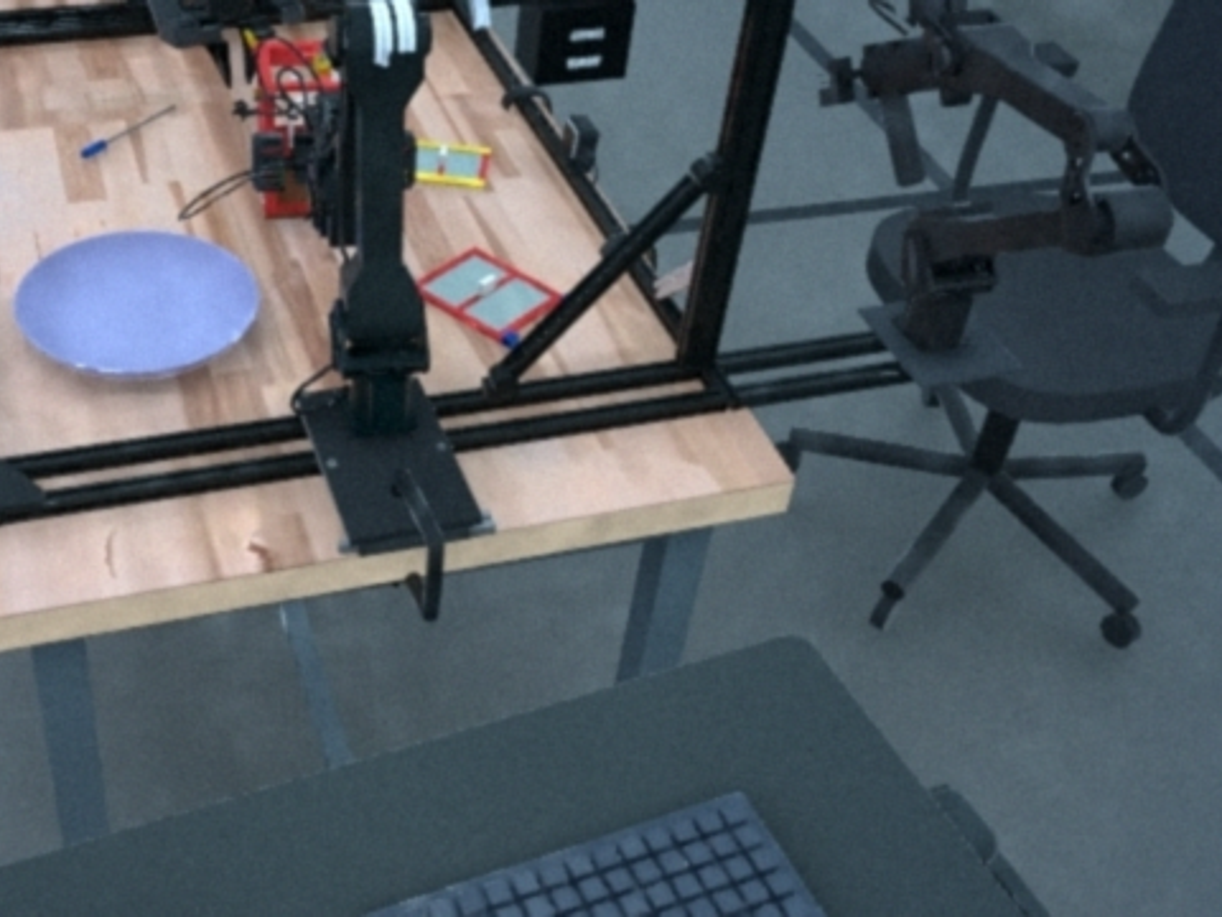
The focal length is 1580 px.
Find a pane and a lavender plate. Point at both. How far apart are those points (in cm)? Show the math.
Pane: at (459, 164), depth ≈ 196.3 cm
Lavender plate: at (67, 296), depth ≈ 170.4 cm
Gap in the image plane ≈ 46.7 cm
Depth gap = 196.3 - 170.4 = 25.9 cm
Distance = √(gap in the image plane² + depth gap²) = √(46.7² + 25.9²) = 53.4 cm
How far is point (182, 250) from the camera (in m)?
1.754
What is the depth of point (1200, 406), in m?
2.100
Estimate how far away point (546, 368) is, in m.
1.671
